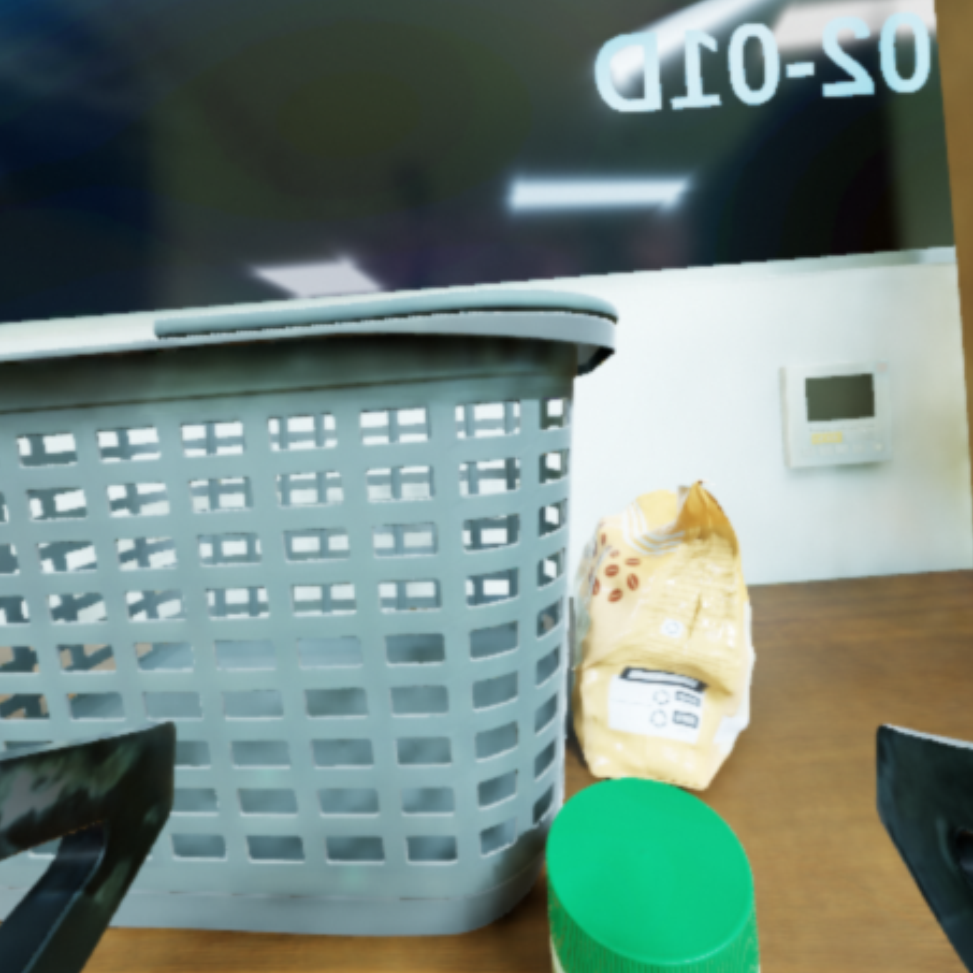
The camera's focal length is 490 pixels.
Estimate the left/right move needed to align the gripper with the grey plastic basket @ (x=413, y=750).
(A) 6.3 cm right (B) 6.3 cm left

(B) 6.3 cm left

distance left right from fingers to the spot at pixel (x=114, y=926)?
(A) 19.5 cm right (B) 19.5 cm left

(B) 19.5 cm left

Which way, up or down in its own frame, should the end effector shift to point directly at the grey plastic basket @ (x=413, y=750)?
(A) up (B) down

(B) down

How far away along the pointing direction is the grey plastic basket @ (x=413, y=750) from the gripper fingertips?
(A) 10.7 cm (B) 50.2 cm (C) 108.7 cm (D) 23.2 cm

(D) 23.2 cm

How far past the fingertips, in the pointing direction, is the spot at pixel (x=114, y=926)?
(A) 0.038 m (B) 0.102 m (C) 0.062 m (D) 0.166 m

(D) 0.166 m

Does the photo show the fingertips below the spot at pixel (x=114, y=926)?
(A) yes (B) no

(B) no

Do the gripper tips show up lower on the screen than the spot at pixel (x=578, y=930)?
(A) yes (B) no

(B) no

